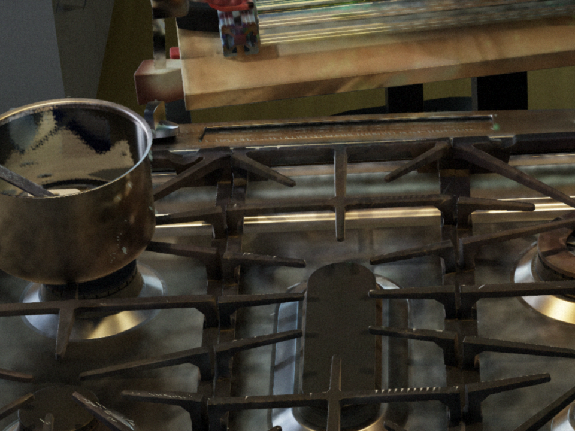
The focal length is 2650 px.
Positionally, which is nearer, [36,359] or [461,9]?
[36,359]

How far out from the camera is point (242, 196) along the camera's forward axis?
2.55m

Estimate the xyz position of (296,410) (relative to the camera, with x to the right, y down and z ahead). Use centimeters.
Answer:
(0.8, 17.1, 231.7)

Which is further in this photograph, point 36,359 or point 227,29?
point 227,29

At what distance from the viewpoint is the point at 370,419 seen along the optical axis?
229.6 centimetres

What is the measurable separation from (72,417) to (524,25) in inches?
32.78

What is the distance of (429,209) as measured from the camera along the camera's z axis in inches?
101.79

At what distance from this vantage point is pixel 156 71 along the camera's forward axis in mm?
2898

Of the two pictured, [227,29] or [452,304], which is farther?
[227,29]

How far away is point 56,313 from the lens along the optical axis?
2.37 m

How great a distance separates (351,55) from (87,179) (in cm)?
44.6

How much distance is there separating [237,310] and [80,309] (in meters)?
0.18

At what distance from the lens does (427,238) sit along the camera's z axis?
2551 millimetres

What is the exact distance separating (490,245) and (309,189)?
0.626ft

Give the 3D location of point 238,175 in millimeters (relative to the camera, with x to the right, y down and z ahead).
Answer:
(-48, -39, 2569)

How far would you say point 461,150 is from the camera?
254.4 cm

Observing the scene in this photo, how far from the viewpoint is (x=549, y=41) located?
2.84 metres
